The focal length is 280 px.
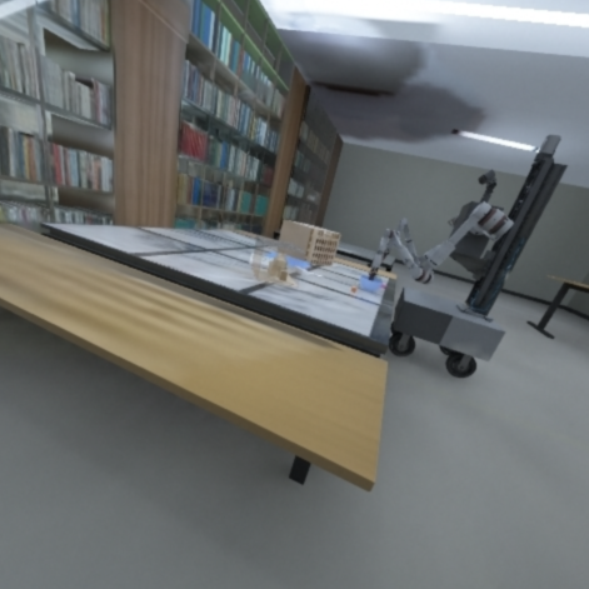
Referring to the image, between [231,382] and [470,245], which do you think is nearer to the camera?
[231,382]

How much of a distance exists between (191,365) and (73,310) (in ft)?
1.39

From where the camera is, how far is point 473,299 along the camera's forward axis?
1.71m

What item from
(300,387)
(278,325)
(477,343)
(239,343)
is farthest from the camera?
(477,343)

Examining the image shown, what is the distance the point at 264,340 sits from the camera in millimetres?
906

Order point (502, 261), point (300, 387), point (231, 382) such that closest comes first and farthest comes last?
point (231, 382)
point (300, 387)
point (502, 261)

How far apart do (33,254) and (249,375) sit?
112.0cm

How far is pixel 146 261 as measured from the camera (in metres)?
1.32

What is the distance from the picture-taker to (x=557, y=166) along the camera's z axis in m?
1.54

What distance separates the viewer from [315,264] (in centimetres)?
229.9

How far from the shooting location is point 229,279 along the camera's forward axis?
4.384 feet

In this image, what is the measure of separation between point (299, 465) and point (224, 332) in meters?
0.47

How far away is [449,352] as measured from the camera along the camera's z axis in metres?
2.07

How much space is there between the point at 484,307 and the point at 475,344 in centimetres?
30.2

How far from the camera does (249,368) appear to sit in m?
0.73

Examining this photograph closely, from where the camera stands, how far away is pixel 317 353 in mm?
907

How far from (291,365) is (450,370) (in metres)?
1.39

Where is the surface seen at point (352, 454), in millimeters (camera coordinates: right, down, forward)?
(113, 317, 519)

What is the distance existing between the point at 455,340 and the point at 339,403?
4.138ft

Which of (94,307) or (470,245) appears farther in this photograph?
(470,245)

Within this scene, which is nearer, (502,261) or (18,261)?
(18,261)

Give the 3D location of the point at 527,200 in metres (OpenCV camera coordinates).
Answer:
(1.257, -0.499, 1.576)

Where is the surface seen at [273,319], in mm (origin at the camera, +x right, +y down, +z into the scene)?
(-87, 104, 1128)
